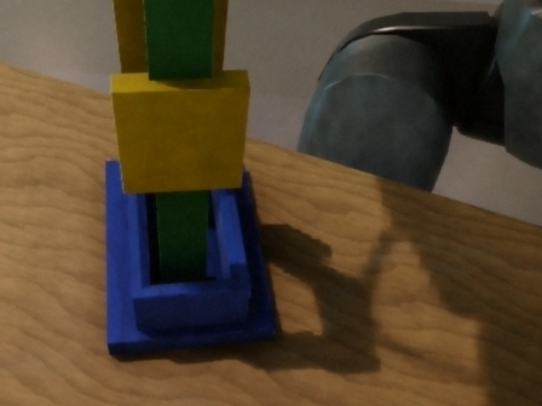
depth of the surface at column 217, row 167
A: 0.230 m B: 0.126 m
B
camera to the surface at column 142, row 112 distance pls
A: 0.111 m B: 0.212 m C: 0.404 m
A
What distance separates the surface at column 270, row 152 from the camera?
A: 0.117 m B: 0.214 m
B
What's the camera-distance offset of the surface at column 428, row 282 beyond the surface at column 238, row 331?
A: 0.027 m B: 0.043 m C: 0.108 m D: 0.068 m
A
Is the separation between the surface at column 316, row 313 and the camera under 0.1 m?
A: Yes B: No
B
